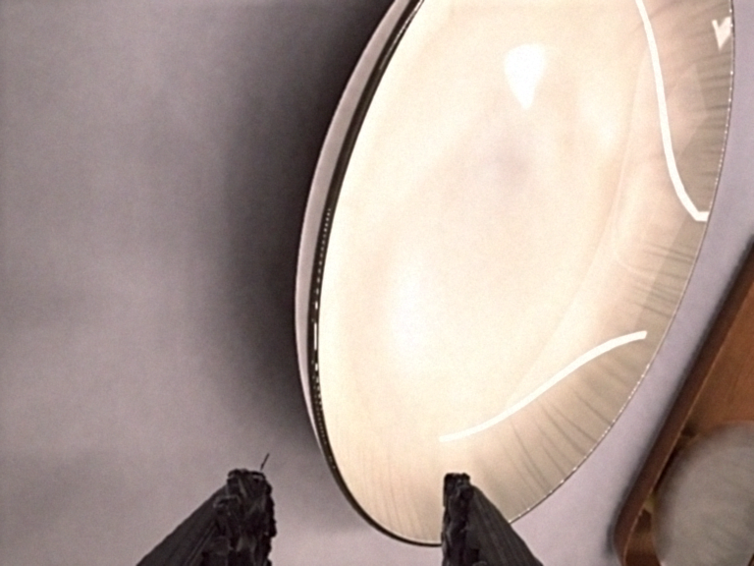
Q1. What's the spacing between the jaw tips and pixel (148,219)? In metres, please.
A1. Pixel (148,219) is 0.065 m away.

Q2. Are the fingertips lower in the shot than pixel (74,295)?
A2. Yes.

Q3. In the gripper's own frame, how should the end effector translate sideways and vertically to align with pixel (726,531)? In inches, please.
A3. Shift 6.8 in to the right and 7.4 in down.

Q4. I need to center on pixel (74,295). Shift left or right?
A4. My answer: left.

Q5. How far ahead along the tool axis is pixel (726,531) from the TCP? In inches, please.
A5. Approximately 7.1 in.

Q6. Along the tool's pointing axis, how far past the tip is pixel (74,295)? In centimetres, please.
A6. Estimated 3.3 cm.

